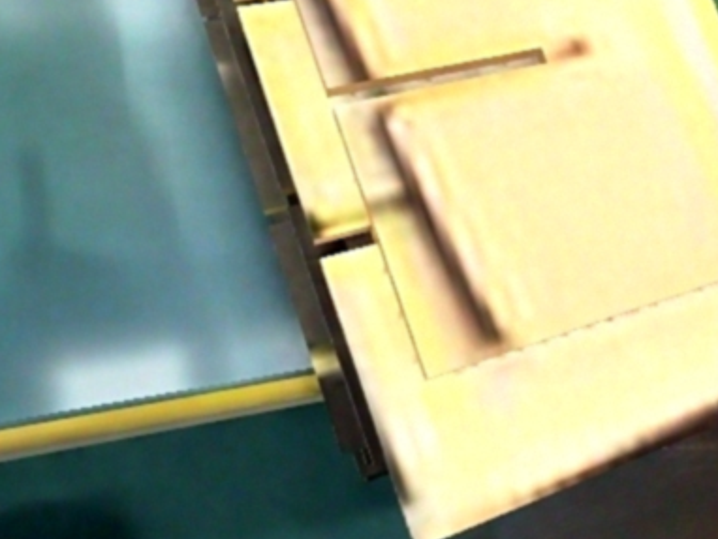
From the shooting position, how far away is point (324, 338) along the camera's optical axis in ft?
0.432

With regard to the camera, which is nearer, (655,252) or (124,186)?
(655,252)

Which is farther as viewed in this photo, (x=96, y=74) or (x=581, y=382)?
(x=96, y=74)

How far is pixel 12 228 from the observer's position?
0.154 m

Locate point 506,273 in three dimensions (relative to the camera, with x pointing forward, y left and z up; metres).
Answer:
(0.108, -0.030, -0.001)

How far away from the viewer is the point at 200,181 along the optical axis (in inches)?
6.33

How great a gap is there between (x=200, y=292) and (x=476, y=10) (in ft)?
0.312

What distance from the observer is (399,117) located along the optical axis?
4.63 inches

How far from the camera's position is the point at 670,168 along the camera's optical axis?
0.388ft

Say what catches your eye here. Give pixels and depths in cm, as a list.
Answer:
- long strip [581,239]: 11.2 cm

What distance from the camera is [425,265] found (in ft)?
0.354

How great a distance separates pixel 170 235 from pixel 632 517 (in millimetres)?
552

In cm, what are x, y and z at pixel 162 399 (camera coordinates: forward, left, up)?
(14.3, 4.8, -3.4)

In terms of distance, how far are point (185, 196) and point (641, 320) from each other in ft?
0.394

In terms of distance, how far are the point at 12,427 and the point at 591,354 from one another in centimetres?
13.5

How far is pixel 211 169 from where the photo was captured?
0.162 m

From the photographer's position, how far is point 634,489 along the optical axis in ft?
1.885
